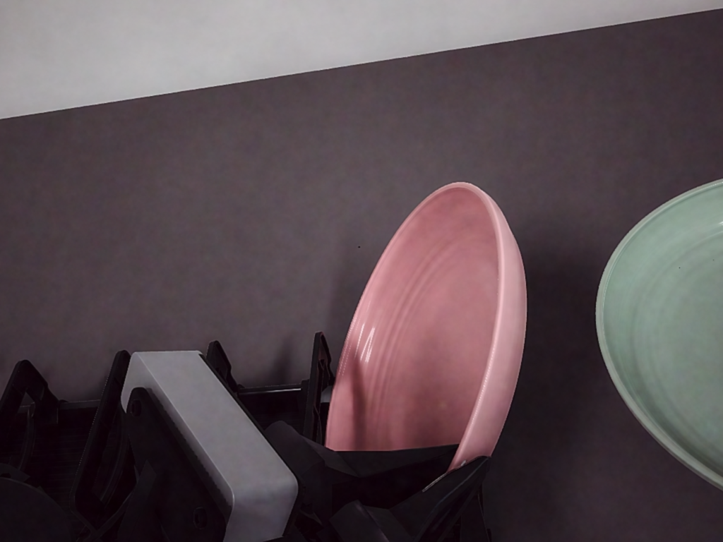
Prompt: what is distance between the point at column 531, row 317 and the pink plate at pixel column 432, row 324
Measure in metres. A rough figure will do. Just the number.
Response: 0.12

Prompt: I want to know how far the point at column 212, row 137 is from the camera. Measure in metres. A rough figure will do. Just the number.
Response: 0.75

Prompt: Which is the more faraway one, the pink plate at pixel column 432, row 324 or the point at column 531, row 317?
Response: point at column 531, row 317

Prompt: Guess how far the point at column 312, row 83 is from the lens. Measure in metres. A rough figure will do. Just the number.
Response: 0.78

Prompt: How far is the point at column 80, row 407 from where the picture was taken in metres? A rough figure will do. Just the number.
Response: 0.52

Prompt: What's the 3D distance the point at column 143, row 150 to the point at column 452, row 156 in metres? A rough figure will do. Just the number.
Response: 0.33

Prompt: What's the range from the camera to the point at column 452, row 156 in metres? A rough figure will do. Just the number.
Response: 0.65

